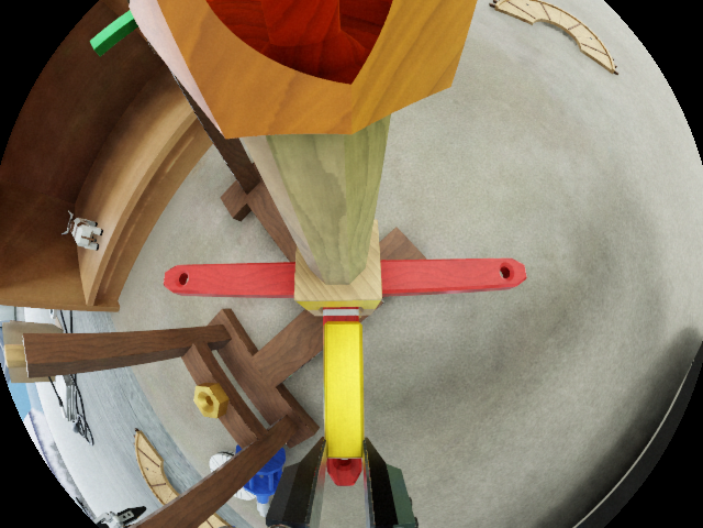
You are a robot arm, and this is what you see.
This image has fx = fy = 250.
[INFO] the ox located at 78,230 depth value (inches): 8
[INFO] the yellow block located at 343,355 or the spot at pixel 513,381 farther away: spot at pixel 513,381
[INFO] the spot at pixel 476,297 depth from viewpoint (inches): 8
[INFO] the spot at pixel 223,411 z distance from camera (inches): 6
[INFO] camera-to-spot at pixel 561,231 distance (inches): 7
[INFO] the spot at pixel 439,205 camera distance (inches): 8
[INFO] larger camera distance the spot at pixel 140,237 or the spot at pixel 385,476: spot at pixel 140,237
